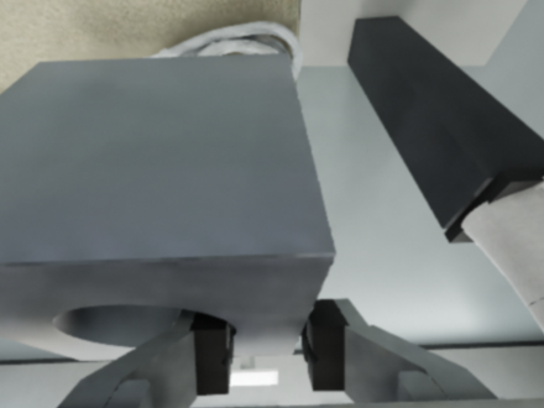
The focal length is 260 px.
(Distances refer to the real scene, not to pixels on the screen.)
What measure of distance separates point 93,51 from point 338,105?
1081 mm

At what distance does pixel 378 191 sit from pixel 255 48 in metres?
1.57

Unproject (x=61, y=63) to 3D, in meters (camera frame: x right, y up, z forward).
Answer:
(-0.074, 0.050, 0.085)

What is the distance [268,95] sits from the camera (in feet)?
0.24

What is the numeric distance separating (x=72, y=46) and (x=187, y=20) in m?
0.10

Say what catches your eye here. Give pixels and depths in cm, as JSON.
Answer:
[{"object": "grey block", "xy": [208, 168], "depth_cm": 5.4}]

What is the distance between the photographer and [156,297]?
5.4 cm

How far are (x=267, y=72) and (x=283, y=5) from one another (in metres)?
0.14

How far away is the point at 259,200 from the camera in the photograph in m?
0.05

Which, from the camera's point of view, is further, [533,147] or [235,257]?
[533,147]

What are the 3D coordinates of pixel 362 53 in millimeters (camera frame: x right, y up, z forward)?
(284, 482, 830)

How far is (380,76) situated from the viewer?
0.73 meters

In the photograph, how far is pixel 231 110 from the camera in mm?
68

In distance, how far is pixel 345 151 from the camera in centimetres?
134.8

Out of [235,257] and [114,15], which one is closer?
[235,257]

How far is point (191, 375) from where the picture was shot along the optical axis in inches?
2.57

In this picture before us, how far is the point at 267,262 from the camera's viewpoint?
0.04 meters

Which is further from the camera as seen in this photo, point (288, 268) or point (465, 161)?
point (465, 161)
